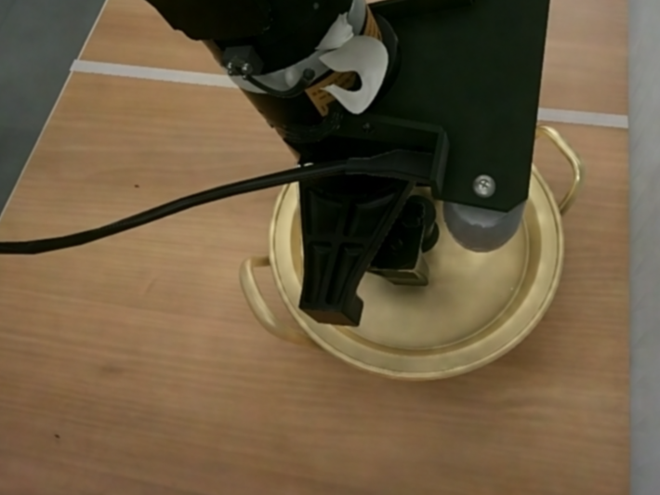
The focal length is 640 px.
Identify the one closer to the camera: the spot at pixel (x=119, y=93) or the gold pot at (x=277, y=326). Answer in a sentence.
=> Between the spot at pixel (x=119, y=93) and the gold pot at (x=277, y=326), the one more in the foreground is the gold pot at (x=277, y=326).
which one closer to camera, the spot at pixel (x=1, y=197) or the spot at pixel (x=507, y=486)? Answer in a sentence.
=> Of the spot at pixel (x=1, y=197) and the spot at pixel (x=507, y=486), the shallower in depth is the spot at pixel (x=507, y=486).
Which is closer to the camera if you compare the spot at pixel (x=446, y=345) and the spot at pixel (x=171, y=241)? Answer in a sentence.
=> Comparing the spot at pixel (x=446, y=345) with the spot at pixel (x=171, y=241), the nearer to the camera is the spot at pixel (x=446, y=345).
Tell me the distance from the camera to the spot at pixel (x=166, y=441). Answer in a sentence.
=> The spot at pixel (x=166, y=441) has a depth from the camera of 411mm.
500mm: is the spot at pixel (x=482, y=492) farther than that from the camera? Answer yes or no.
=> no
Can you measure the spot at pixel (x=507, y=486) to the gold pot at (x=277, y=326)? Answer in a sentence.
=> In the real scene, the spot at pixel (x=507, y=486) and the gold pot at (x=277, y=326) are separated by 168mm, point to point.
